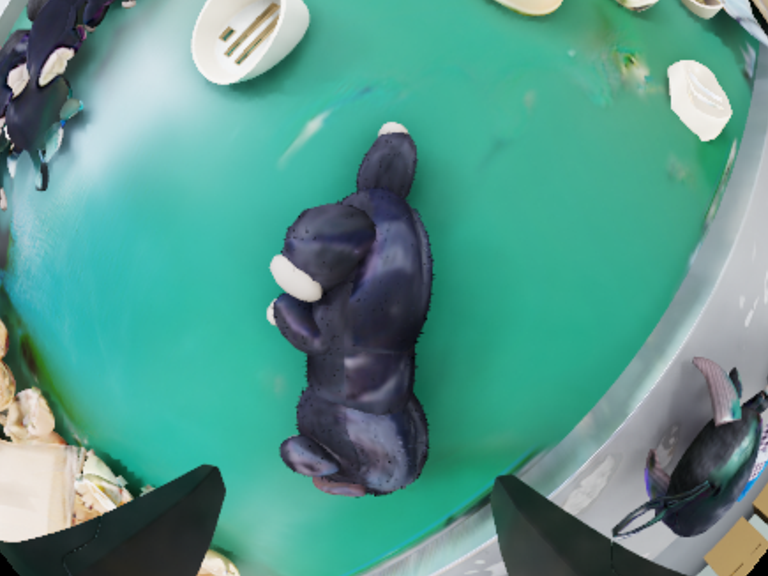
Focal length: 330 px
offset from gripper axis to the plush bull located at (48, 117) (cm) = left 20.8, up 14.6
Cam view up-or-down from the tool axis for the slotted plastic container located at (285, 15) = up
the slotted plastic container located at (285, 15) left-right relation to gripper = left
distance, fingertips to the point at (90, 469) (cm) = 23.7
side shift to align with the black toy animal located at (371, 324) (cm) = right 0.4
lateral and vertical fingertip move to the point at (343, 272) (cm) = left 0.4, up 5.1
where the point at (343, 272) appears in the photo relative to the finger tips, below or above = above
